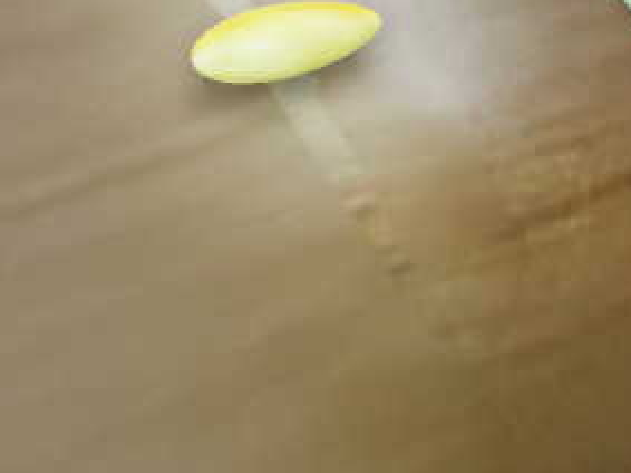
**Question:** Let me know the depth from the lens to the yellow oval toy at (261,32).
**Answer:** Somewhere near 376 mm.

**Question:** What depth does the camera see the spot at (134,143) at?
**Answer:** Approximately 379 mm.

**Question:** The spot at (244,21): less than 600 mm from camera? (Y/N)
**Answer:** Y.

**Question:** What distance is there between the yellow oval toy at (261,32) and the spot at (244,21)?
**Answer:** roughly 7 mm

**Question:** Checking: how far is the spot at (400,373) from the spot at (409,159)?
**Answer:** About 69 mm apart.

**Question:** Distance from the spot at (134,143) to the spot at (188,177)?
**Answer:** 20 mm or so.

